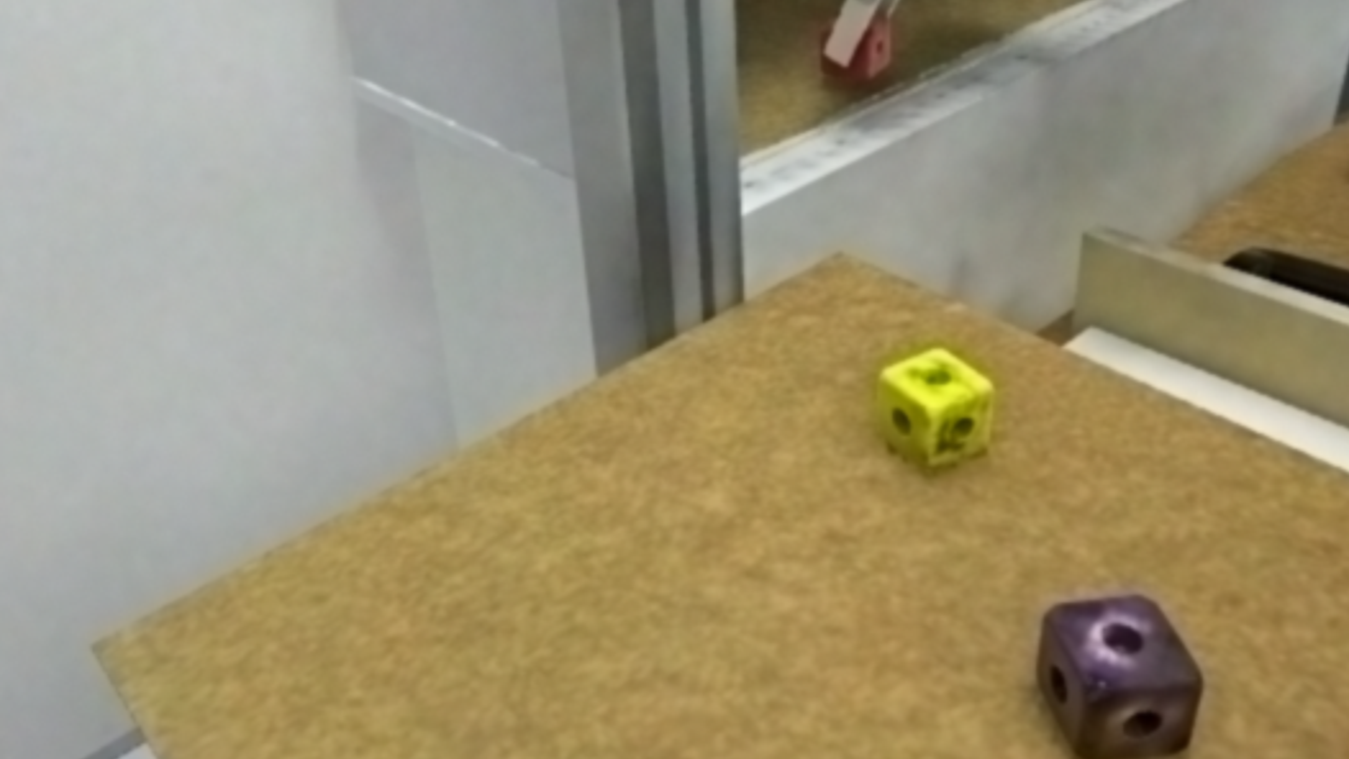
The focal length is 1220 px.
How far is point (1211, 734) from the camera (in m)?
0.378
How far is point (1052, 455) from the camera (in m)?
0.495
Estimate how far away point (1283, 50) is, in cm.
107.0
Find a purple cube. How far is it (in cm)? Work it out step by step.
Pixel: (1093, 693)
Opposite edges: (1039, 687), (1199, 670)
Size in pixels = √((1199 - 1039)² + (687 - 670)²) = 161 px
Physical size ≈ 5.0 cm
Distance = focal length · physical size / size in pixels = 1220 · 5.0 / 161 = 37.9 cm
